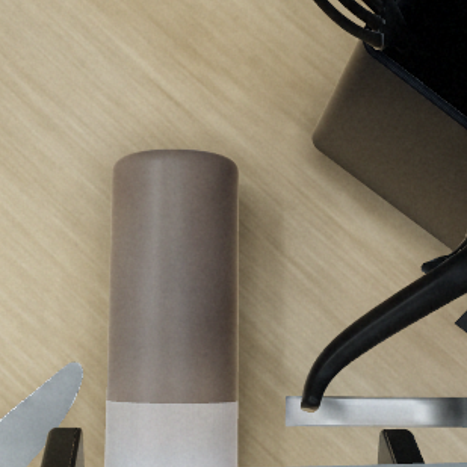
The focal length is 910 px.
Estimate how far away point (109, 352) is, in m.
0.326
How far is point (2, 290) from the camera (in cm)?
36.0
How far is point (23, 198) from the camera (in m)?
0.366
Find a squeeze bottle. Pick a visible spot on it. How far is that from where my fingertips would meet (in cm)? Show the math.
Where the fingertips would meet: at (229, 451), depth ≈ 20.8 cm
Squeeze bottle: at (153, 383), depth ≈ 30.9 cm
Ahead = object depth - fingertip depth = 30.9 - 20.8 = 10.1 cm
Right of the fingertips ≈ -2.2 cm
Down from the fingertips ≈ 0.3 cm
Distance = √(ahead² + right² + down²) = √(10.1² + (-2.2)² + 0.3²) = 10.3 cm
